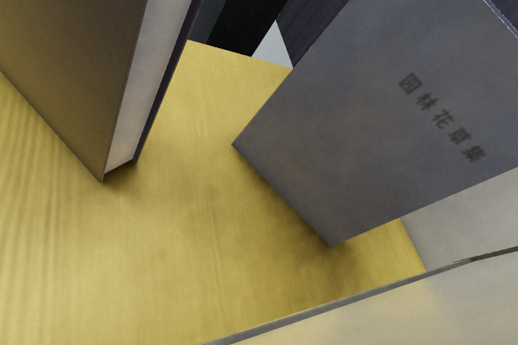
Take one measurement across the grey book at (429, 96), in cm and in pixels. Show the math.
Actual size ≈ 24.1 cm
Opposite edges: (298, 212), (511, 24)
Apparent size = √((511 - 298)² + (212 - 24)²) = 284 px
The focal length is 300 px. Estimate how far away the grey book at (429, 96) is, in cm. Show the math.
Distance = focal length × actual size / apparent size = 300 × 24.1 / 284 = 25.5 cm
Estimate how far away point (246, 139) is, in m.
0.327
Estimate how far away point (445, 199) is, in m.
0.399
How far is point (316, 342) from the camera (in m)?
0.073
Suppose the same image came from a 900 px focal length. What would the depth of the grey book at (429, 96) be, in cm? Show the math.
Distance = focal length × actual size / apparent size = 900 × 24.1 / 284 = 76.4 cm
